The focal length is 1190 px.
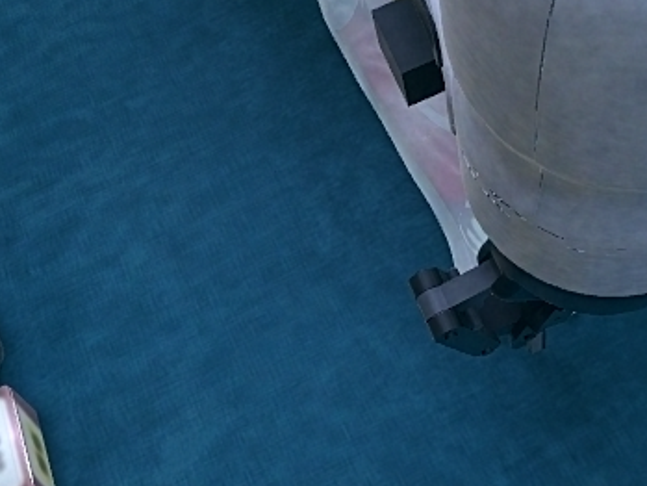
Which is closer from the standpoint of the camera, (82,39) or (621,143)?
(621,143)

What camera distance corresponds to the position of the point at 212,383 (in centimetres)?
56.8

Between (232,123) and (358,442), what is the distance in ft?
0.677

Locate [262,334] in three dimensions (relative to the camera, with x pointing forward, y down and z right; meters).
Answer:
(0.576, 0.044, -0.030)

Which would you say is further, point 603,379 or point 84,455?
point 84,455

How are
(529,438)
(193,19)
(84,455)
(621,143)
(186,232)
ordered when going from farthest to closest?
(193,19), (186,232), (84,455), (529,438), (621,143)

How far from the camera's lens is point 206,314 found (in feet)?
1.936

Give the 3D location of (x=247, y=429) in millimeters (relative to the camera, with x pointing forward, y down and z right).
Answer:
(551, 86, -35)

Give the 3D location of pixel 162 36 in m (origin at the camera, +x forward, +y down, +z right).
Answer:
(0.704, -0.122, -0.095)

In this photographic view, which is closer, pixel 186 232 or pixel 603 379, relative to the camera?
pixel 603 379

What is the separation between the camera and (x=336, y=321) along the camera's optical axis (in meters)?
0.570

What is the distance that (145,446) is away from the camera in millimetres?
559

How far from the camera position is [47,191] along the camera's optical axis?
660 millimetres

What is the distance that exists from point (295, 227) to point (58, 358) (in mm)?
136

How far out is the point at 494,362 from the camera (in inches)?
21.18

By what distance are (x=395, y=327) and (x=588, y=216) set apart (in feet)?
0.909

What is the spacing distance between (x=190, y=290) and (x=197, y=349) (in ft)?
0.115

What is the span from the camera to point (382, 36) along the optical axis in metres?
0.382

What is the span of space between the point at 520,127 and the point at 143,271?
0.388 metres

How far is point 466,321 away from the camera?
429mm

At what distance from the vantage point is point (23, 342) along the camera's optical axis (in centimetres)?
60.9

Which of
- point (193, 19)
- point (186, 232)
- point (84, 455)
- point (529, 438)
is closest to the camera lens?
point (529, 438)

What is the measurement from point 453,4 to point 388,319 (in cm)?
33.5
